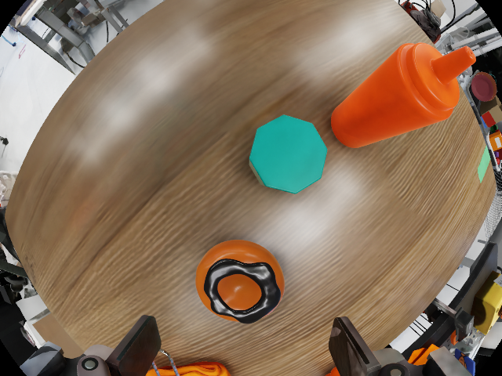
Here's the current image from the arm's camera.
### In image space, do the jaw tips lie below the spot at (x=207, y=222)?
Yes.

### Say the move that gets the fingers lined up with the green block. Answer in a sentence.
The end effector points straight at the green block after shifting 2.1 centimeters to the right and 8.9 centimeters up.

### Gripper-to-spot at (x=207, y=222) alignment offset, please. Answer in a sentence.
To aim the arm at the spot at (x=207, y=222), jog it 2.7 centimeters to the left and 4.8 centimeters up.

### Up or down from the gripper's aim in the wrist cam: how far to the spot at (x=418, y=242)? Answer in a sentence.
In the gripper's frame, the spot at (x=418, y=242) sits relative to its pointing line, up or down, at 2.0 centimeters up.

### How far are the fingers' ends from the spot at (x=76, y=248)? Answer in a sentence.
Right now, the spot at (x=76, y=248) is 17.3 centimeters from the gripper tips.

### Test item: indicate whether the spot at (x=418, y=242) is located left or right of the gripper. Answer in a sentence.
In the photo, the spot at (x=418, y=242) is found to the right of the gripper.

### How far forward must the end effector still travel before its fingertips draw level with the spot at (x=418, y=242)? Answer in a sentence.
The forward offset of the spot at (x=418, y=242) from the gripper's fingertips along the tool axis is 5.2 centimeters.

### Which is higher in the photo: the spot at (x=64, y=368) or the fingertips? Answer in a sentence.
In the photo, the fingertips appear higher than the spot at (x=64, y=368).

